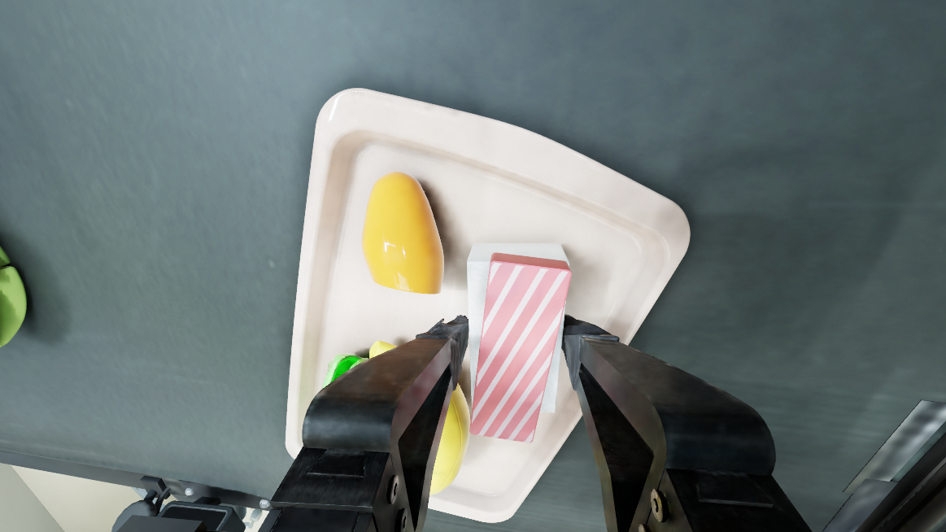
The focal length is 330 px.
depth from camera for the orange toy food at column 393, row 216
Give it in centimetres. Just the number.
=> 11.7
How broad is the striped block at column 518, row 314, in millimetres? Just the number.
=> 26
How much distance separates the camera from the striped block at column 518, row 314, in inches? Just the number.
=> 4.3
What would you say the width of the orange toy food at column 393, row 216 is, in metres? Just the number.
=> 0.028
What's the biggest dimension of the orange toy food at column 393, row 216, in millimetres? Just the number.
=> 44
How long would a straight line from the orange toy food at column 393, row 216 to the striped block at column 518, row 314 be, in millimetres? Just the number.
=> 56
